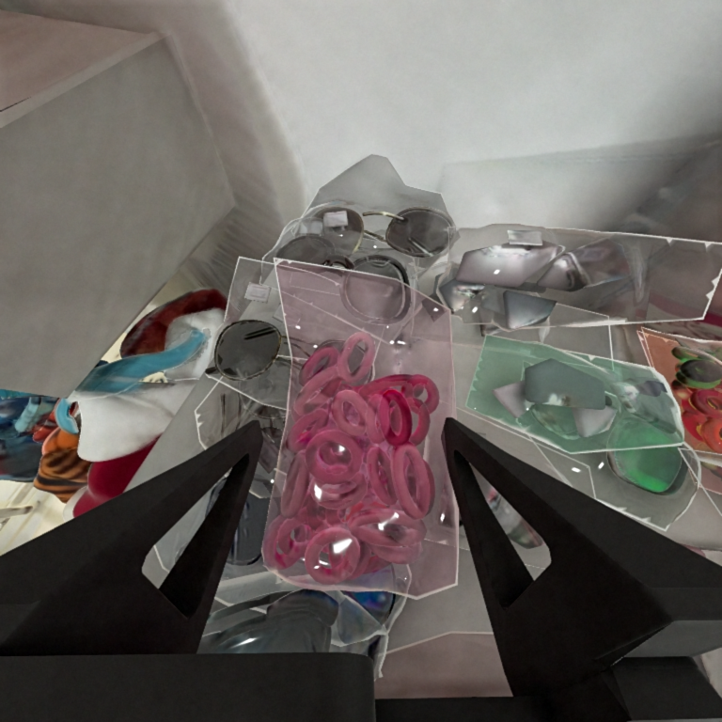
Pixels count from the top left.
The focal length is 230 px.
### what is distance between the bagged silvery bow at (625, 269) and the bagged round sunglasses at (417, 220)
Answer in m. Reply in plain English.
The distance of the bagged silvery bow at (625, 269) from the bagged round sunglasses at (417, 220) is about 0.128 m.

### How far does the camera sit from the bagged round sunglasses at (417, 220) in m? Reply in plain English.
From the lens, the bagged round sunglasses at (417, 220) is about 0.169 m away.

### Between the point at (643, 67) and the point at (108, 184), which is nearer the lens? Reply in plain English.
Between the point at (643, 67) and the point at (108, 184), the nearer to the camera turns out to be the point at (643, 67).

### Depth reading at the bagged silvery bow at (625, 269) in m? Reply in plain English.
In camera coordinates, the bagged silvery bow at (625, 269) has a depth of 0.134 m.

